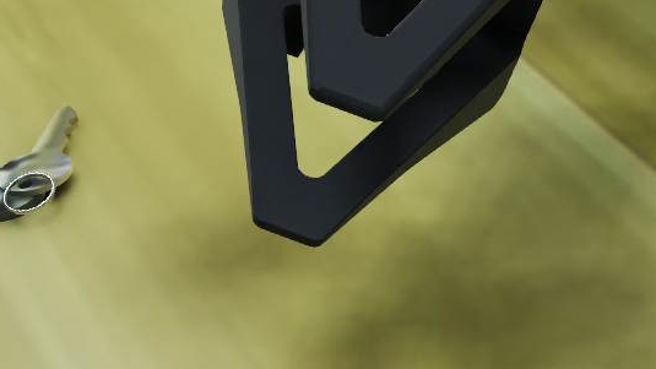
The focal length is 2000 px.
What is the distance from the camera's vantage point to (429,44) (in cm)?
37.0

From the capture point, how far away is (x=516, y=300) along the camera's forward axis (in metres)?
0.512

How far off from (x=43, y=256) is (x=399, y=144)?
0.582ft

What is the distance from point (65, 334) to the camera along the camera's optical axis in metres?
0.535

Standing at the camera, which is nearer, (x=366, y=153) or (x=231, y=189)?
(x=366, y=153)

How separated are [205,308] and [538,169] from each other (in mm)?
102

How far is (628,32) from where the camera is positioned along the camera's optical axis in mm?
607

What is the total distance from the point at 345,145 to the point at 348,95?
0.222 m

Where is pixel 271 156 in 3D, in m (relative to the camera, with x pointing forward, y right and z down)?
(0.409, -0.012, -0.006)

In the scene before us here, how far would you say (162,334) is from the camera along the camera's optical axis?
1.729 ft

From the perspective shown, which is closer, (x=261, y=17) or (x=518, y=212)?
(x=261, y=17)

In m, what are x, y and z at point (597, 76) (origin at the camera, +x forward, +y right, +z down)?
(0.590, 0.080, -0.032)

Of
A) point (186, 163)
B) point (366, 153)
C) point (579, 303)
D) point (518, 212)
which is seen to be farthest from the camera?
point (186, 163)

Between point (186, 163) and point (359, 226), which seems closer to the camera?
point (359, 226)

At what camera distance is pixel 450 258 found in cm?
53.2

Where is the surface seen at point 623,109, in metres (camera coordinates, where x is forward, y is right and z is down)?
(0.574, 0.085, -0.021)

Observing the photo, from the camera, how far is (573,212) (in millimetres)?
538

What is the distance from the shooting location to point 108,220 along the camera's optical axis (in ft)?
1.886

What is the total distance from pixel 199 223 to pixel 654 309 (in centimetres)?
13.6

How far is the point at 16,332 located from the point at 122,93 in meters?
0.117

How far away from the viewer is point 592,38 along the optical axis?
608 mm

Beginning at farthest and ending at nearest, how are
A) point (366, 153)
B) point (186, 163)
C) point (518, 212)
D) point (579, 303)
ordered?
1. point (186, 163)
2. point (518, 212)
3. point (579, 303)
4. point (366, 153)

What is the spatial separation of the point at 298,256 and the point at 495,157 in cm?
6.6
